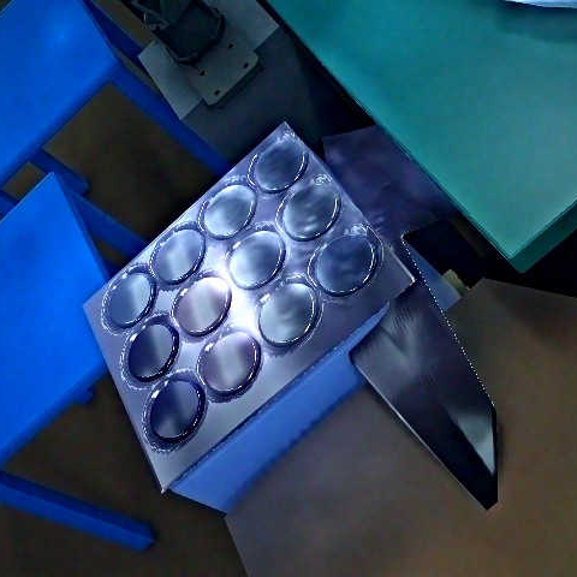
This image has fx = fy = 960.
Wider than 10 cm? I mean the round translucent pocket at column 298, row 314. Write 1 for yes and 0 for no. 0
